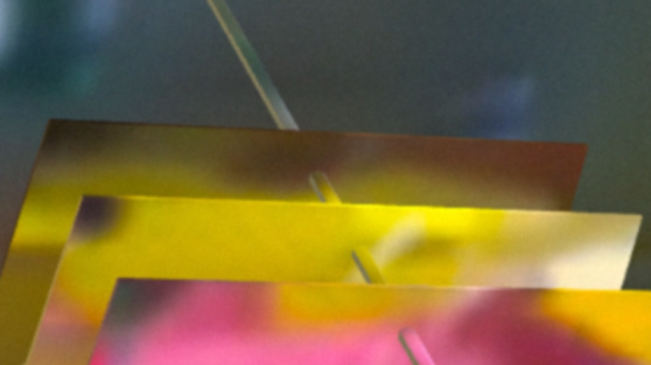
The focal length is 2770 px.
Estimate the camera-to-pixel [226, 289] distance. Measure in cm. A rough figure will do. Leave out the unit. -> 41
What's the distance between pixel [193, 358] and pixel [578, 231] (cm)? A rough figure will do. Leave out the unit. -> 7
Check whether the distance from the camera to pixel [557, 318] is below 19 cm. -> no
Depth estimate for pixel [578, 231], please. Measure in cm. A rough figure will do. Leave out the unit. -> 45
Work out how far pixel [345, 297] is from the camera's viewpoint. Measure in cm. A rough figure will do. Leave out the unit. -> 41
